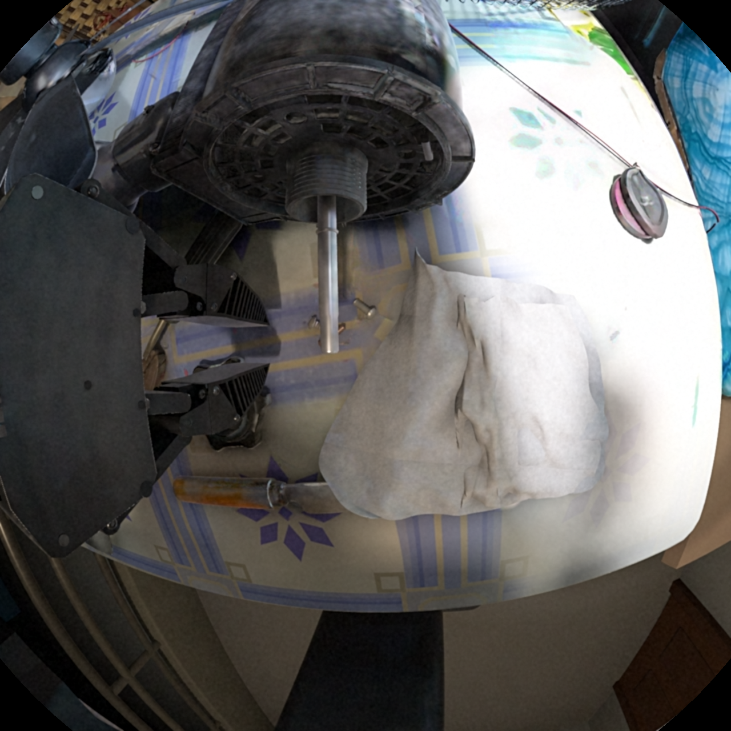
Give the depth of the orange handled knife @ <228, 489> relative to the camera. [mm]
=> 208
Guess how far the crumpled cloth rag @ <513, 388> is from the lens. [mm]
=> 173
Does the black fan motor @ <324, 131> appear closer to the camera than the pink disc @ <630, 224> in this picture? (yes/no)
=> yes
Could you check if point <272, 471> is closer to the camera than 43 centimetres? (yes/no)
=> yes
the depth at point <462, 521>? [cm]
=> 20.2
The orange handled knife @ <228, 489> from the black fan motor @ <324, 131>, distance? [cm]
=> 22.5
